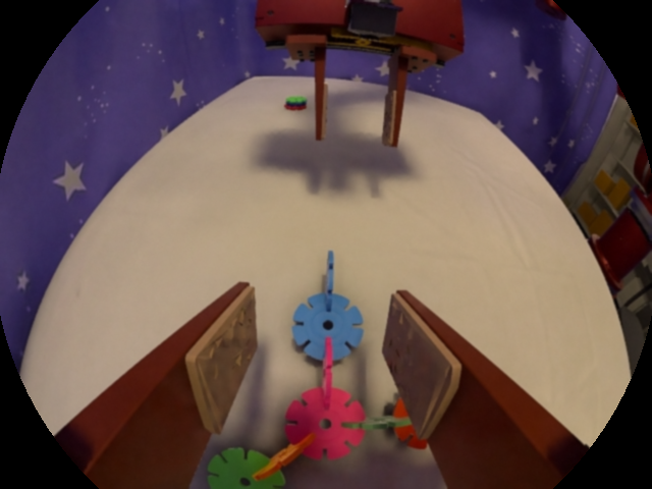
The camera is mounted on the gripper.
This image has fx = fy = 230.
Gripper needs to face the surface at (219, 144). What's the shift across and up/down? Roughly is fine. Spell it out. left by twelve centimetres, then up by twelve centimetres
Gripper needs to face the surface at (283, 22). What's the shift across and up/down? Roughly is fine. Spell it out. left by two centimetres, then up by sixteen centimetres
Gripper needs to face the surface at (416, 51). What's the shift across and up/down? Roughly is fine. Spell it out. right by six centimetres, then up by fourteen centimetres
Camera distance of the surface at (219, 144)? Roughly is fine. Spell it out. twenty-three centimetres
